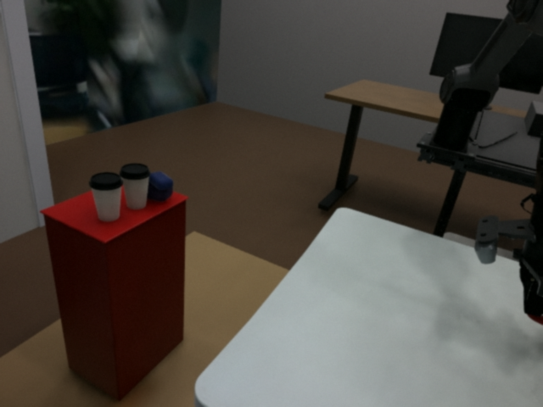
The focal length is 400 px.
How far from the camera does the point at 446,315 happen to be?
64.8cm

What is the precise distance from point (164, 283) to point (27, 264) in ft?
3.06

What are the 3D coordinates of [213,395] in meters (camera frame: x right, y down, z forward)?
(-0.068, 0.225, 0.472)

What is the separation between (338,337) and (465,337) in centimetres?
20.0

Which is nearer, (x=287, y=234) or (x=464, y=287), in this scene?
(x=464, y=287)

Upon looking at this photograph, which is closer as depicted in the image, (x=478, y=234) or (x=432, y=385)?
(x=432, y=385)

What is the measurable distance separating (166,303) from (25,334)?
0.59 m

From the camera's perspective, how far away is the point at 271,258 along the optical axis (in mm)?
2095

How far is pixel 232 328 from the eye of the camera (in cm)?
162.5

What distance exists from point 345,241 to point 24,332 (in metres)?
1.32

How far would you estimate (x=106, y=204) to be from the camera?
1.06m

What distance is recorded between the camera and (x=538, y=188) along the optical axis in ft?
1.71

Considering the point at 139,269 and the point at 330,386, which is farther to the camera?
the point at 139,269

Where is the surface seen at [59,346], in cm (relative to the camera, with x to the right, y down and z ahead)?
(-76.4, 51.6, 145.4)

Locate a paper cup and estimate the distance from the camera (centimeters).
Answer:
(102, 192), 103.3 centimeters

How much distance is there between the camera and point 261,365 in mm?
519

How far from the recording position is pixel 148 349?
4.409ft

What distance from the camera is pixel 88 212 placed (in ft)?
3.67
